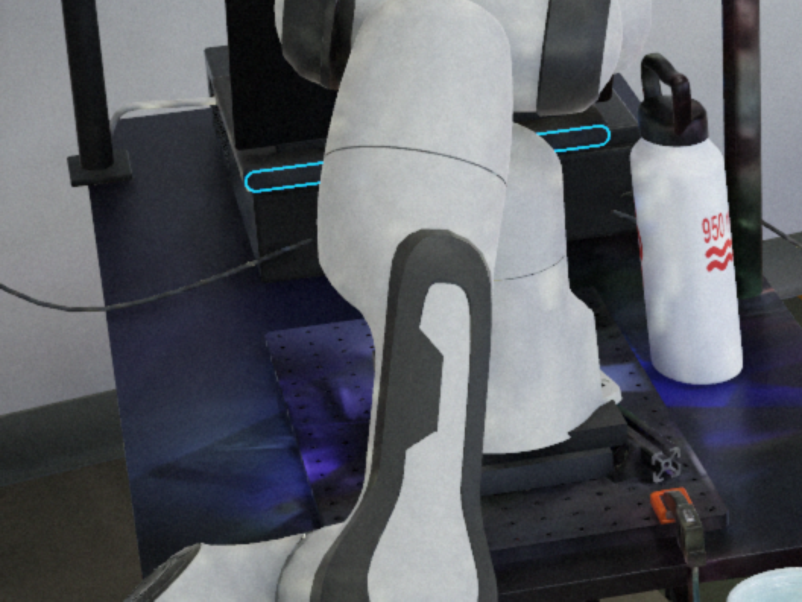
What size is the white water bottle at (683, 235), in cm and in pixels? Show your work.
Real size ≈ 21.1 cm
Opposite edges: (675, 147), (699, 384)
Apparent size = sqrt((699 - 675)^2 + (384 - 147)^2) = 238 px
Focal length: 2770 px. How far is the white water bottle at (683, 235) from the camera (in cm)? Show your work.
Distance from the camera = focal length * real size / apparent size = 2770 * 21.1 / 238 = 245.6 cm
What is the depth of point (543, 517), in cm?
213.0
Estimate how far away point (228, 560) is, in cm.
155.0
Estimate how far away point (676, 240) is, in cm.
230.2
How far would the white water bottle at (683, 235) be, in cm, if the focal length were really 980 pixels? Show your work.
Distance from the camera = focal length * real size / apparent size = 980 * 21.1 / 238 = 86.9 cm
